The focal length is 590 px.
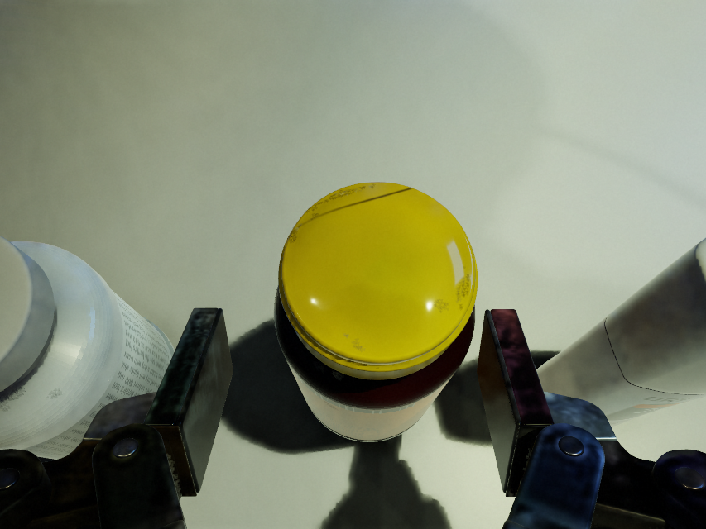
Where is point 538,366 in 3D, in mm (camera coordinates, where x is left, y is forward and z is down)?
(-69, 218, 38)

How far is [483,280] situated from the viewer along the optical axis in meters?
0.231

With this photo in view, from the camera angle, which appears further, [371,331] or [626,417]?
[626,417]

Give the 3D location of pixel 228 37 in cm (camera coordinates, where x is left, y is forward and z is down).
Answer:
(5.8, 27.8, -10.6)

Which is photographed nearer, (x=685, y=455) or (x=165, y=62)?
(x=685, y=455)

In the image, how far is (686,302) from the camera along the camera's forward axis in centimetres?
11.2

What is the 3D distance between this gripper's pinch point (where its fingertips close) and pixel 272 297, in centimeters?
8.4

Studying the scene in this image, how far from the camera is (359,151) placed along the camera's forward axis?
25.4cm

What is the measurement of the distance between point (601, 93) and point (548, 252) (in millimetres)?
85

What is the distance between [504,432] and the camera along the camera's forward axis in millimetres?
120

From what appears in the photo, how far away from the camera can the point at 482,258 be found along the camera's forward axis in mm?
235

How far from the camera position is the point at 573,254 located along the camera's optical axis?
9.27 inches

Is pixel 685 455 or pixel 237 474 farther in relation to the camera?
pixel 237 474

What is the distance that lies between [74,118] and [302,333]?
0.651 feet

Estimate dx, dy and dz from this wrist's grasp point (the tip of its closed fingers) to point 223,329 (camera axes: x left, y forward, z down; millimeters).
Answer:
(31, -10, 0)

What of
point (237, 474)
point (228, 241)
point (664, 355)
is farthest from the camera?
point (228, 241)

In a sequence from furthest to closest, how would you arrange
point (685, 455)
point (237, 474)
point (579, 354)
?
point (237, 474) → point (579, 354) → point (685, 455)

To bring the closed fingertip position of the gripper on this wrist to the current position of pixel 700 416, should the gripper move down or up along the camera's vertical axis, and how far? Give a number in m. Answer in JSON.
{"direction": "down", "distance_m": 0.040}

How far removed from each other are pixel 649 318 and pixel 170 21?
9.85 inches

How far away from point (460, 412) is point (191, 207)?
0.439 feet

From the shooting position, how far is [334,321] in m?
0.112

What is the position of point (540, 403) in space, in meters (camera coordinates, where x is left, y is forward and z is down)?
(-0.036, 0.114, 0.027)

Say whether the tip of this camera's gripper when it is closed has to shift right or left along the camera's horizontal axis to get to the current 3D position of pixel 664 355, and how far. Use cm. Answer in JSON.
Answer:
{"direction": "right", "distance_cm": 6.5}

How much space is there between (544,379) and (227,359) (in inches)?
4.30

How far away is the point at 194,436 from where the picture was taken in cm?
11.9

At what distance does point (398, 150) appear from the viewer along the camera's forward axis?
0.254 meters
